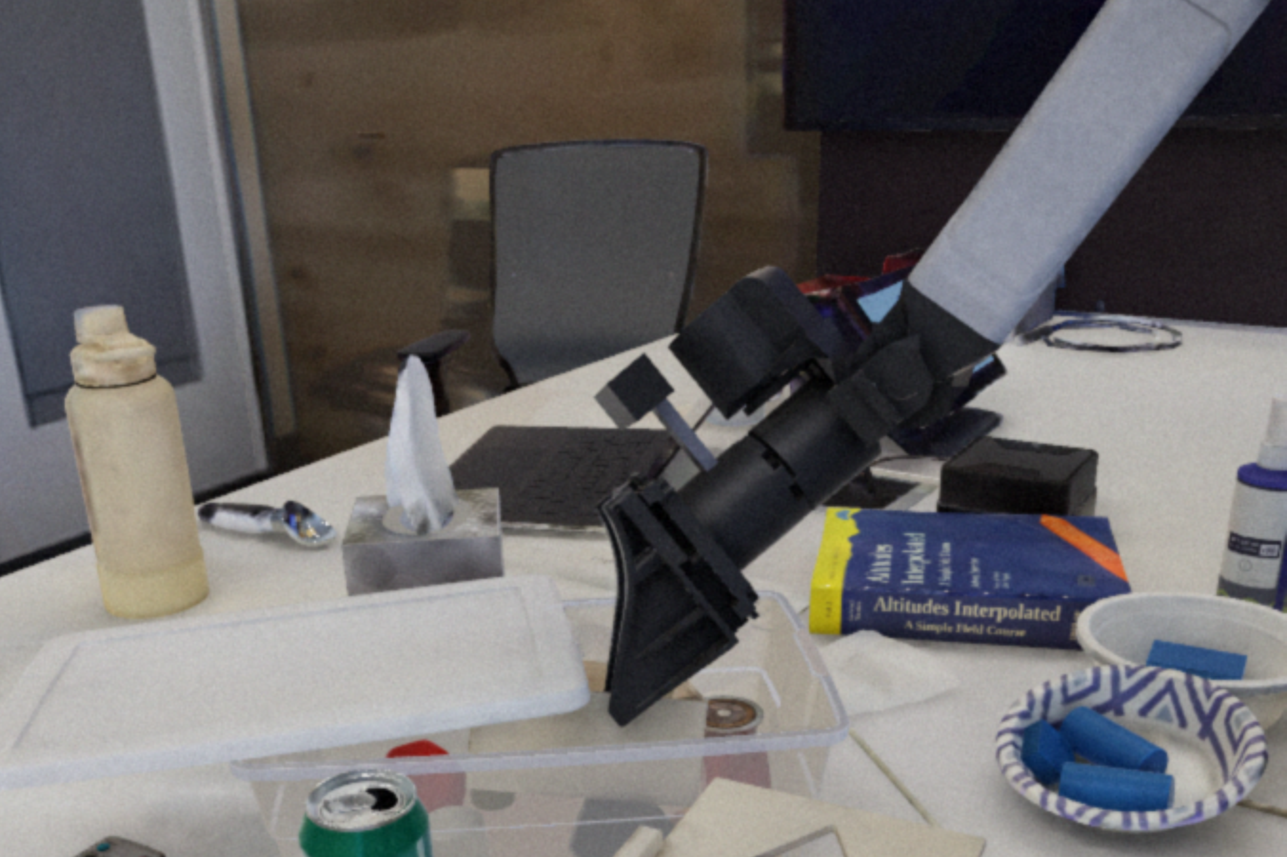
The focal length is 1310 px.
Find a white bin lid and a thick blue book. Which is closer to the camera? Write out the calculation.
White bin lid: at (297, 648), depth ≈ 79.5 cm
Thick blue book: at (926, 574), depth ≈ 104.9 cm
Depths: 79.5 < 104.9
Closer to the camera: white bin lid
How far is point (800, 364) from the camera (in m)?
0.700
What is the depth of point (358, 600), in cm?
85.7
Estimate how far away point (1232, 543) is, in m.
0.974
